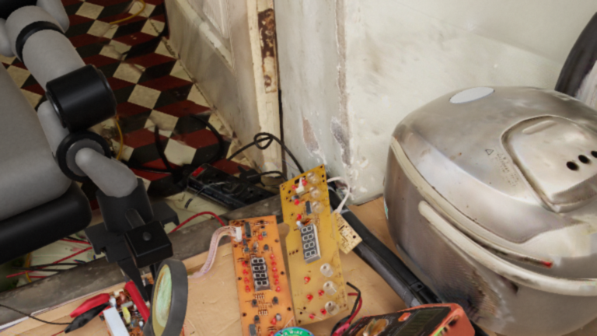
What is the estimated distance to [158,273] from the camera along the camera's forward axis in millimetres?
714

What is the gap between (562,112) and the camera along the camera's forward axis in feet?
3.018

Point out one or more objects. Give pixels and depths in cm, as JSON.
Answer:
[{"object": "yellow display circuit board", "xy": [312, 267], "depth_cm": 98.0}, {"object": "orange display circuit board", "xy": [265, 299], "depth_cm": 97.1}]

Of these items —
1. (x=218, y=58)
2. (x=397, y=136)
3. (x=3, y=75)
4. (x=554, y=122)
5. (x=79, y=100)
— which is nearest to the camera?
(x=79, y=100)

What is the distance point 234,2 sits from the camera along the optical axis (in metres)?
1.205

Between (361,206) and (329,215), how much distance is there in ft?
0.331

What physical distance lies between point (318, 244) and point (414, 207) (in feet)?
0.481

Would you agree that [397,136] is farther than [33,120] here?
No

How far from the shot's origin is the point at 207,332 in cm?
93.9

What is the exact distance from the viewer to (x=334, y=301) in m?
0.931

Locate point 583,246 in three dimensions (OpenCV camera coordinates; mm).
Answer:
(297, 82, 813)

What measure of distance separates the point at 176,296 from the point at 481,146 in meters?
0.395

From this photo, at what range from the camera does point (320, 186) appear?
105.5cm

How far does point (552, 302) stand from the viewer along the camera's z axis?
85.3 cm

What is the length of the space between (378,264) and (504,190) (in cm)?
22.3

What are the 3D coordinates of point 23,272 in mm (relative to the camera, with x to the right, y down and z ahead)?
(-420, 160, 1190)

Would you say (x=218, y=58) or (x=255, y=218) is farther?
(x=218, y=58)

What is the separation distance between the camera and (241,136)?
139.7 centimetres
